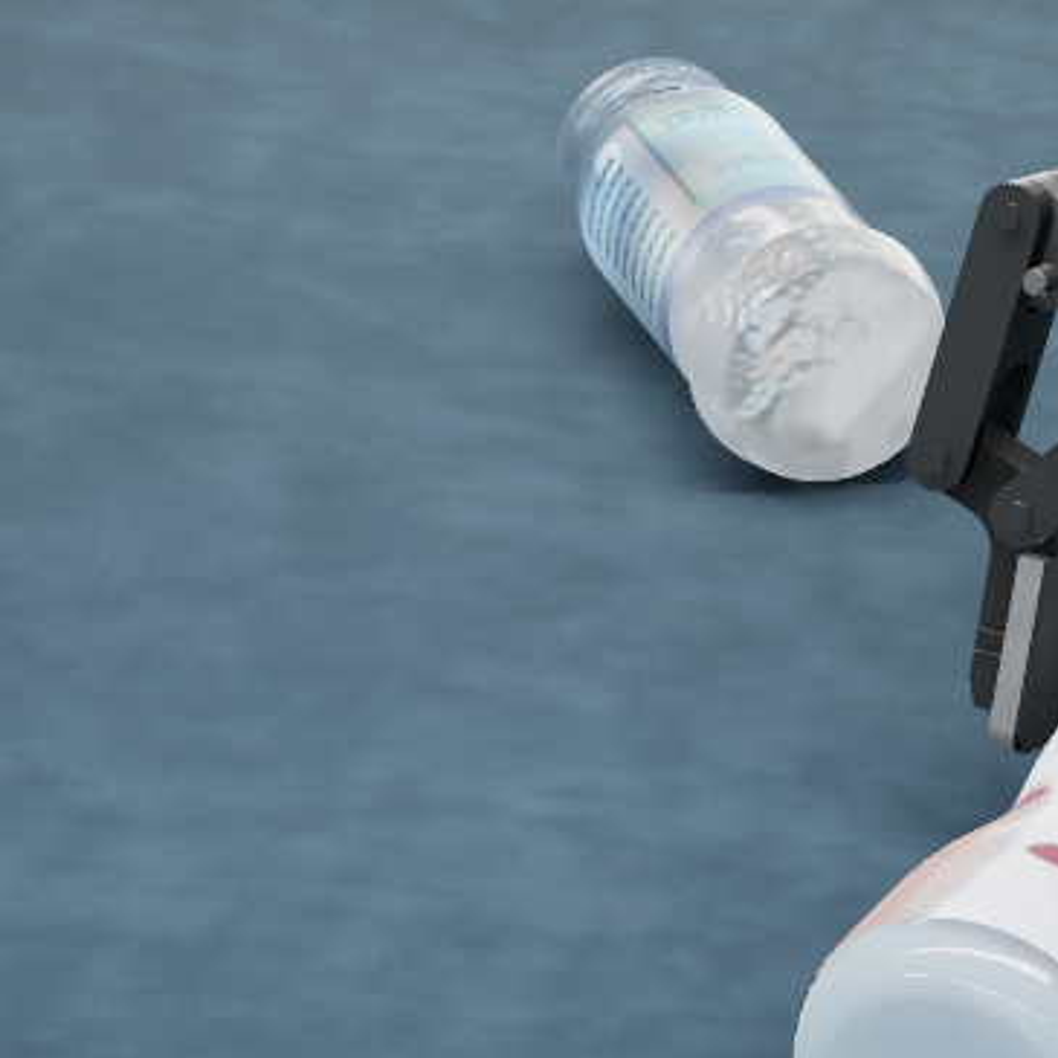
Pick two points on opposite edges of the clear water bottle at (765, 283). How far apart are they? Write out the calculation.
Physical size ≈ 5.1 cm
Edges: (678, 370), (846, 203)
Size in the image = √((846 - 678)² + (370 - 203)²) = 237 px
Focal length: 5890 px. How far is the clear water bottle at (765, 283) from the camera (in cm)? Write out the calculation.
Distance from the camera = focal length × physical size / size in the image = 5890 × 5.1 / 237 = 126.7 cm
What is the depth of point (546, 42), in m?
1.456
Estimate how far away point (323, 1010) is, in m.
1.043
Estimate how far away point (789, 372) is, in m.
1.228
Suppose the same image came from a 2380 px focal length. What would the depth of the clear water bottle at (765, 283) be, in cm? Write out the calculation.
Distance from the camera = focal length × physical size / size in the image = 2380 × 5.1 / 237 = 51.2 cm
